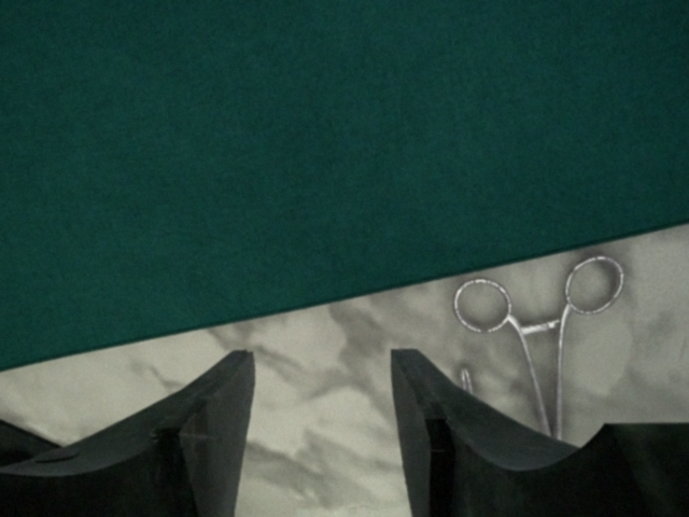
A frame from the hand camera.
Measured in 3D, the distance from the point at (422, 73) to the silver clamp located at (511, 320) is 10.4 centimeters.
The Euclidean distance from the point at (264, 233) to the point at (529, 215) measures 10.3 centimeters.
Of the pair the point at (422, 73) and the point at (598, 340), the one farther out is the point at (598, 340).
